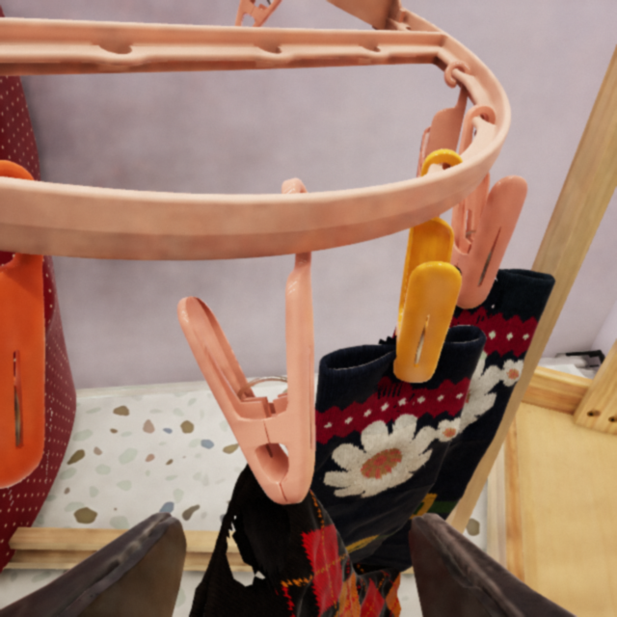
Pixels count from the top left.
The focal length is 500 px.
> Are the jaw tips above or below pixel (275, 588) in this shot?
Above.
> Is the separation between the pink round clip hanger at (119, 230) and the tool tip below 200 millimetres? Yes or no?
Yes.
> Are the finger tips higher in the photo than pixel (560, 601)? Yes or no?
Yes.
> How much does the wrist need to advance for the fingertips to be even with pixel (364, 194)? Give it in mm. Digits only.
49
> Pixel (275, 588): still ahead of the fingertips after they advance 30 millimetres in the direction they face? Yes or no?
No.
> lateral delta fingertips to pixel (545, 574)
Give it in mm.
right by 209
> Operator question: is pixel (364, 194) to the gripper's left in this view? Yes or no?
No.
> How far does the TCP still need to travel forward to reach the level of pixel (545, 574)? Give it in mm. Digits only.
154
